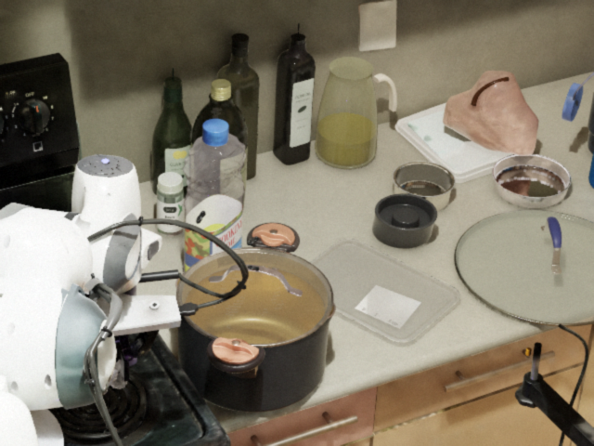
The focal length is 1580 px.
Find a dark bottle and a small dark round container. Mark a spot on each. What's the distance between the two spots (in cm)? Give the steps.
Dark bottle: at (297, 130), depth ≈ 277.7 cm
Small dark round container: at (395, 213), depth ≈ 262.5 cm
Difference across the image ≈ 21.9 cm
Depth difference = 277.7 - 262.5 = 15.2 cm
Total distance = sqrt(difference across the image^2 + depth difference^2) = sqrt(21.9^2 + 15.2^2) = 26.7 cm
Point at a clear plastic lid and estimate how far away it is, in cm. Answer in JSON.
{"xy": [406, 307], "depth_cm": 250.1}
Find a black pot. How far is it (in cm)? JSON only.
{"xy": [236, 377], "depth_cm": 224.9}
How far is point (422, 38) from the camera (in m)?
2.88
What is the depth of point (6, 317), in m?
1.50
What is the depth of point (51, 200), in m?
2.54
